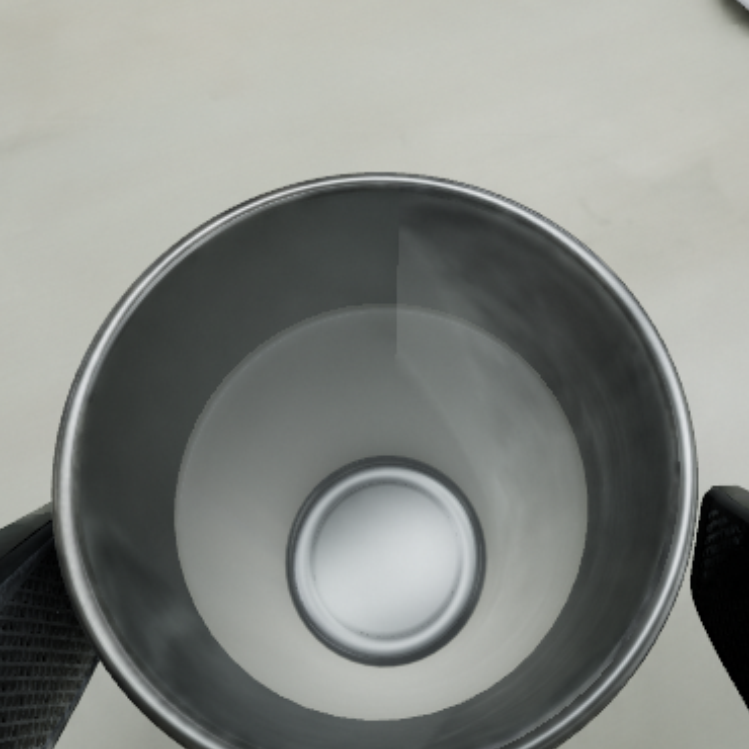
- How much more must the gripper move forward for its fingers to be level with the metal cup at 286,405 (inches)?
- 0.9 inches
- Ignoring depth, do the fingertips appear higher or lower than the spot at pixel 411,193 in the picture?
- lower
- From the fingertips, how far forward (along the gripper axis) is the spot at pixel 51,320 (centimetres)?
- 13.0 centimetres
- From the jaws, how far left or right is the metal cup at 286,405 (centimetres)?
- left: 2.4 centimetres
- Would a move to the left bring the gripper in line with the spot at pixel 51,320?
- yes
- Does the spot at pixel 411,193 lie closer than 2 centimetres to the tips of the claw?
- no
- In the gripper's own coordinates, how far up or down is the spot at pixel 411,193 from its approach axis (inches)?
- up: 2.3 inches
